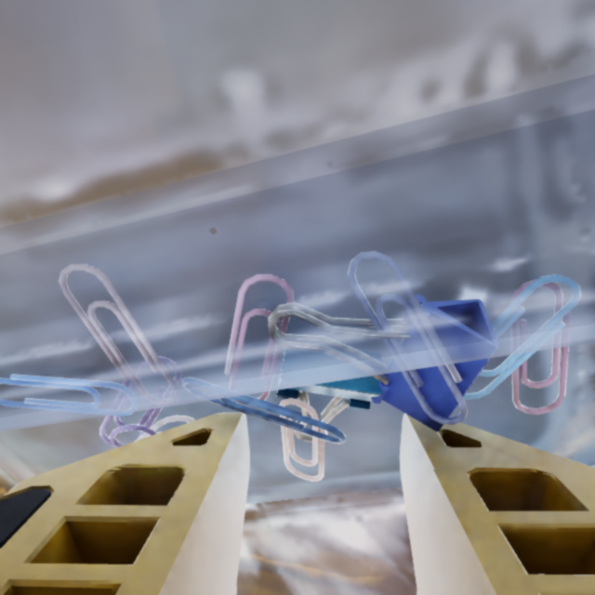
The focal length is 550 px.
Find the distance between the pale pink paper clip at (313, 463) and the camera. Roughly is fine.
10 cm
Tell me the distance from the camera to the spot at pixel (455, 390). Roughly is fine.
8 cm
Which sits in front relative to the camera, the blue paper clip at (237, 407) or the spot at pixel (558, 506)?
The spot at pixel (558, 506)
